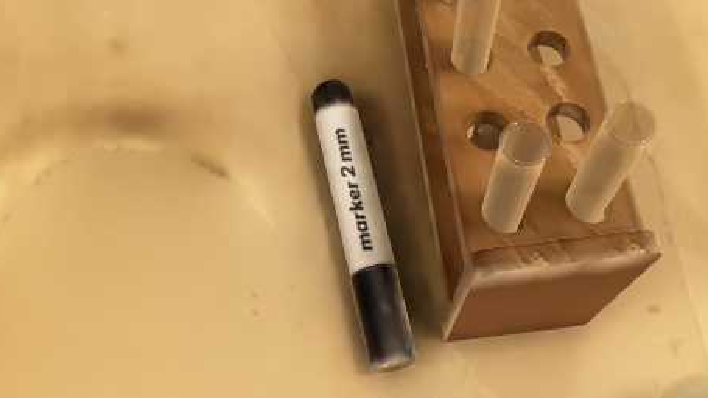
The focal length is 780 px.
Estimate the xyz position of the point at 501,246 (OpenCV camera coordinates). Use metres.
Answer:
(0.043, 0.014, 0.230)

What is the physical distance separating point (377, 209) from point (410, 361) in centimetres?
5.9

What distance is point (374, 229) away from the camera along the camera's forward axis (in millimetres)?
296

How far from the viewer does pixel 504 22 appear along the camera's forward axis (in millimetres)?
260

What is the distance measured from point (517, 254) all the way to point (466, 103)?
0.056 metres

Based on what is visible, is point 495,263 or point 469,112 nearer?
point 495,263

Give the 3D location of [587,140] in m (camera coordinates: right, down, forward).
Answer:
(0.072, -0.018, 0.243)

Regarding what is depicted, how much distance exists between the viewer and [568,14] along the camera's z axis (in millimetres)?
261

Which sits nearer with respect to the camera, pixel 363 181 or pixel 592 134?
pixel 592 134

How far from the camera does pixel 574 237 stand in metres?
0.231

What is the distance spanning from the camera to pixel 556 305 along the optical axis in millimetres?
263

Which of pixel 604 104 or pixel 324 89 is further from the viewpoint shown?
pixel 324 89

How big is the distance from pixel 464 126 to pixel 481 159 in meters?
0.012

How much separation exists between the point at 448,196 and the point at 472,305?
0.177 ft

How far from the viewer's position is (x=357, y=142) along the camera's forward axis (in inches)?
12.24

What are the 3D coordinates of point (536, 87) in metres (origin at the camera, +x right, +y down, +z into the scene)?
(0.058, -0.036, 0.251)

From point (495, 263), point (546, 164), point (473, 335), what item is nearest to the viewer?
point (495, 263)

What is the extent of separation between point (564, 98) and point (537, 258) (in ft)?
0.196

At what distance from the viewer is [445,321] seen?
11.31 inches

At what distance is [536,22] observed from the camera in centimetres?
26.0

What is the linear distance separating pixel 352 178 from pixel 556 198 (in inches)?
3.61

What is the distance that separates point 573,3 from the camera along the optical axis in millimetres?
263

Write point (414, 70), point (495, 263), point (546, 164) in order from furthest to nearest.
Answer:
point (414, 70) > point (546, 164) > point (495, 263)
